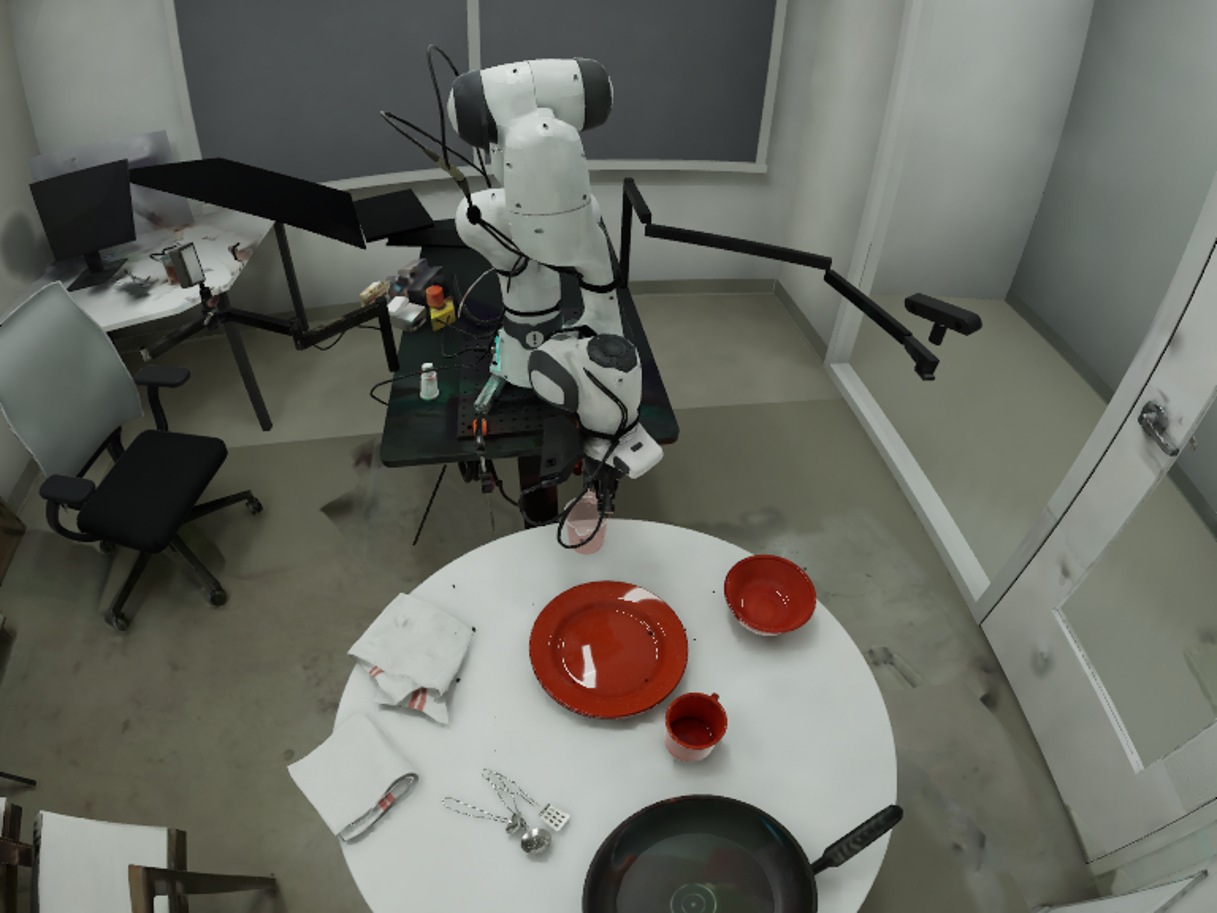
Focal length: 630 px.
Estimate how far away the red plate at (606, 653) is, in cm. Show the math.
Physical span ≈ 25.7 cm
Edge pixels: (529, 649), (687, 649)
Apparent span = 687 - 529 = 158 px
Depth = focal length · physical span / apparent span = 630 · 25.7 / 158 = 102.5 cm
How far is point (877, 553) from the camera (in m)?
2.114
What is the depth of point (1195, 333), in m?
0.980
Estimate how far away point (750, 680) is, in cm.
98.8
